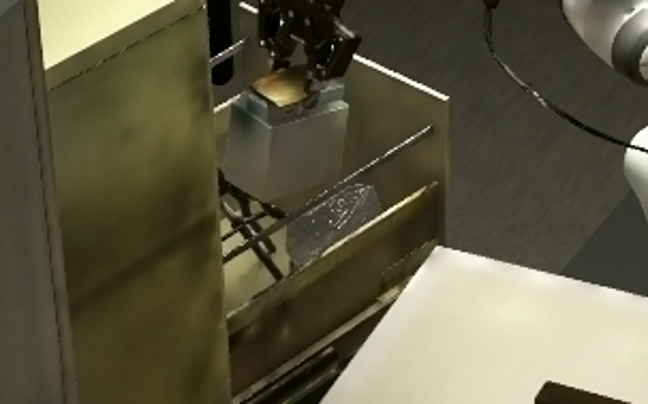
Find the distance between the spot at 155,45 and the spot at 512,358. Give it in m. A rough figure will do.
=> About 0.6 m
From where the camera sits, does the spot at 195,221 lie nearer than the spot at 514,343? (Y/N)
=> N
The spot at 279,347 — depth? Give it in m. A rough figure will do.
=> About 3.2 m
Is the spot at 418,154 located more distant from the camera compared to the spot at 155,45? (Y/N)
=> Y
